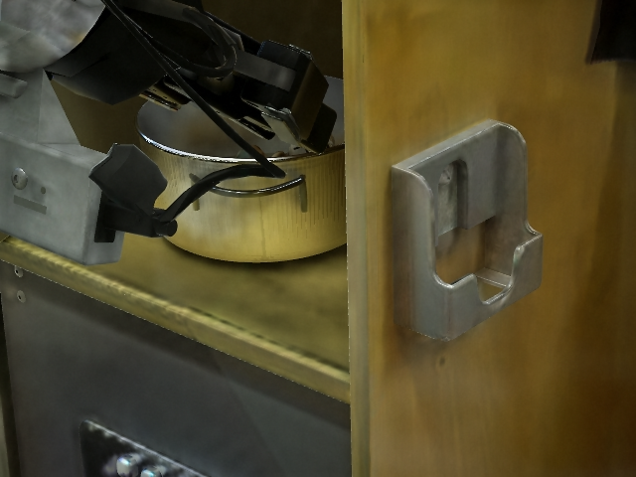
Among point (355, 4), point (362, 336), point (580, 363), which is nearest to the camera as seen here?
point (355, 4)

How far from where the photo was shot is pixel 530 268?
82.5 cm

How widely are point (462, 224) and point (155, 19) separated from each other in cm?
18.2

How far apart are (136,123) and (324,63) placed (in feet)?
0.781

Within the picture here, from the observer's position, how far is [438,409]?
857 mm

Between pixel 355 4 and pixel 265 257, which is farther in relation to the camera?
pixel 265 257

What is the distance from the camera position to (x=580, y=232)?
91.0 cm

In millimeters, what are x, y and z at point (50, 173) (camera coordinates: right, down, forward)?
(-98, -24, 678)

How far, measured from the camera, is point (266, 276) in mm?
919

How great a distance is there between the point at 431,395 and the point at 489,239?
0.076m

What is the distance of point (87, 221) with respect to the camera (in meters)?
0.668

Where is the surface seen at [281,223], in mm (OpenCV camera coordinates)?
(-18, -8, 912)

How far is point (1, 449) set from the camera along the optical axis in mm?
1039

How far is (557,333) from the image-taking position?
91.9cm

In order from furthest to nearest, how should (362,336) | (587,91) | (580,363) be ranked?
(580,363) → (587,91) → (362,336)

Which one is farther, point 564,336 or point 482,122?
point 564,336

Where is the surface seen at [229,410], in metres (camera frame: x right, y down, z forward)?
(-0.043, 0.083, 0.894)

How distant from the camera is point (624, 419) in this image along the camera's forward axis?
0.995 m

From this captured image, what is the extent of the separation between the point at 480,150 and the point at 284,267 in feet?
0.503

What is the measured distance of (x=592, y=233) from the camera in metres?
0.919

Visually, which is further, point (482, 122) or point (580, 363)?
point (580, 363)

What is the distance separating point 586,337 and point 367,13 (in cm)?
27.0

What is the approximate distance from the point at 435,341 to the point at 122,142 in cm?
27.7
